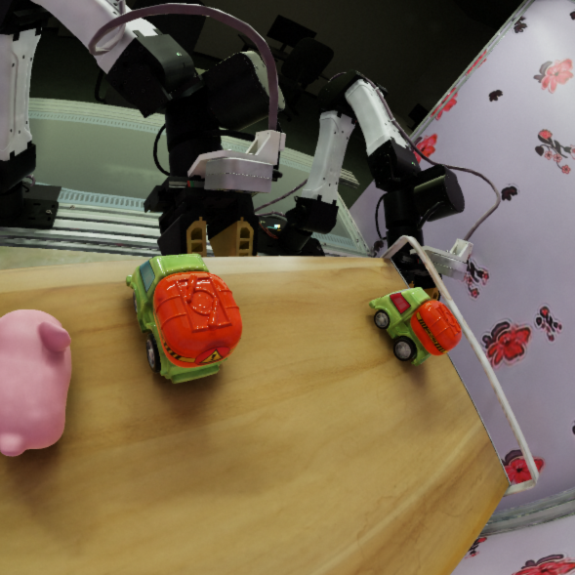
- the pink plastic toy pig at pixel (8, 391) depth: 0.056 meters
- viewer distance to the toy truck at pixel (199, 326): 0.087 meters
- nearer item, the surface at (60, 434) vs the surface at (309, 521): the surface at (60, 434)
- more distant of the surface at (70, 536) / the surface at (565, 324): the surface at (565, 324)
